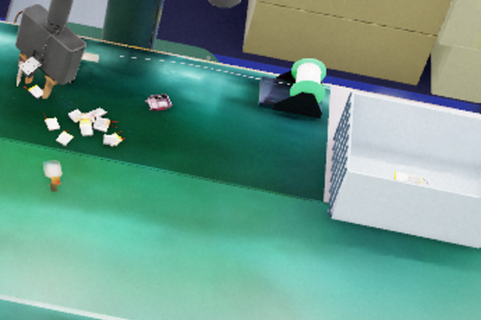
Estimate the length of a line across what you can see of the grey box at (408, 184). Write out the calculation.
Actual span: about 25.3 cm
Edge pixels: (399, 232), (424, 107)
Span in the image = sqrt((424 - 399)^2 + (232 - 107)^2) = 127 px
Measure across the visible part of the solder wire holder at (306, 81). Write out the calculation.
Actual span: about 10.3 cm
Edge pixels: (288, 112), (296, 62)
Span in the image = sqrt((296 - 288)^2 + (112 - 62)^2) = 51 px
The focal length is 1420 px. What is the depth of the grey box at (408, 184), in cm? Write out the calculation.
Depth = focal length * actual span / span in the image = 1420 * 25.3 / 127 = 282.9 cm
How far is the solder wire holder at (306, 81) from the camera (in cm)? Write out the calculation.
Depth = focal length * actual span / span in the image = 1420 * 10.3 / 51 = 286.8 cm
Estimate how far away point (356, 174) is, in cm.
264.2
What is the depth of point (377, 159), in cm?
285.6
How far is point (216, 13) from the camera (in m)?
4.067
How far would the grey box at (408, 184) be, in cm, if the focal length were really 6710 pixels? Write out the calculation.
Depth = focal length * actual span / span in the image = 6710 * 25.3 / 127 = 1336.7 cm
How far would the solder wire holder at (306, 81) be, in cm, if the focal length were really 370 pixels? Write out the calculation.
Depth = focal length * actual span / span in the image = 370 * 10.3 / 51 = 74.7 cm
